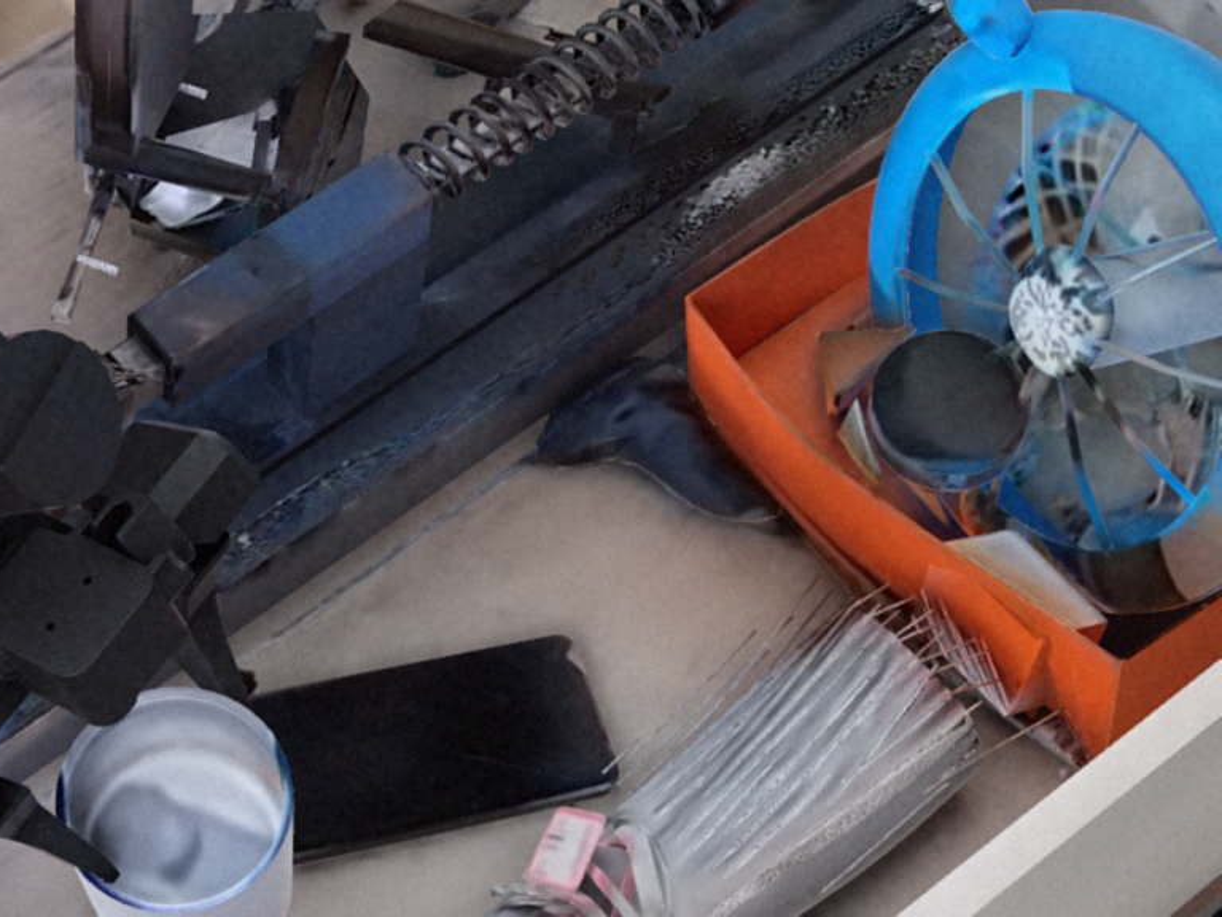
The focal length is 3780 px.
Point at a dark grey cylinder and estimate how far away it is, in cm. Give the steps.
Pixel: (936, 427)
Edges: (923, 486), (974, 332)
Apparent size = sqrt((974 - 923)^2 + (486 - 332)^2) = 162 px
True size: about 6.7 cm
Depth = focal length * true size / apparent size = 3780 * 6.7 / 162 = 156.3 cm
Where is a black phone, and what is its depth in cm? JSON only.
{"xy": [519, 699], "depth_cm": 154.0}
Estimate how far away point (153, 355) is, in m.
1.445
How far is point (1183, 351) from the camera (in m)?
1.571
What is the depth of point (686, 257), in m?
1.625
